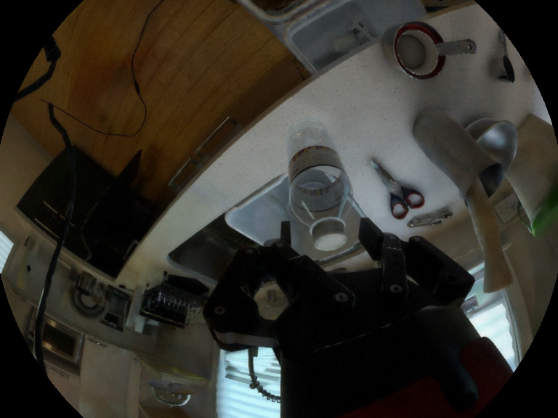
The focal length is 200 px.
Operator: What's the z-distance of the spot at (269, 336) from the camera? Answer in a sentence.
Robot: From the lens, the spot at (269, 336) is about 68 millimetres away.
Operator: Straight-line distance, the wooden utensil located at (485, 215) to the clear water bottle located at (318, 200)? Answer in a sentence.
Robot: Between the wooden utensil located at (485, 215) and the clear water bottle located at (318, 200), the distance is 218 millimetres.
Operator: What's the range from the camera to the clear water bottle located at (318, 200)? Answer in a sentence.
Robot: Relative to the camera, the clear water bottle located at (318, 200) sits at a depth of 164 millimetres.
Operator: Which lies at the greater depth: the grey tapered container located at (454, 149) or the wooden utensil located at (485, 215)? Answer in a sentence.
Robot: In this photo, of the grey tapered container located at (454, 149) and the wooden utensil located at (485, 215), the more distant one is the grey tapered container.
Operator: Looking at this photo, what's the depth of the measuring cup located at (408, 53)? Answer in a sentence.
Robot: Looking through the camera, the measuring cup located at (408, 53) is about 164 millimetres away.
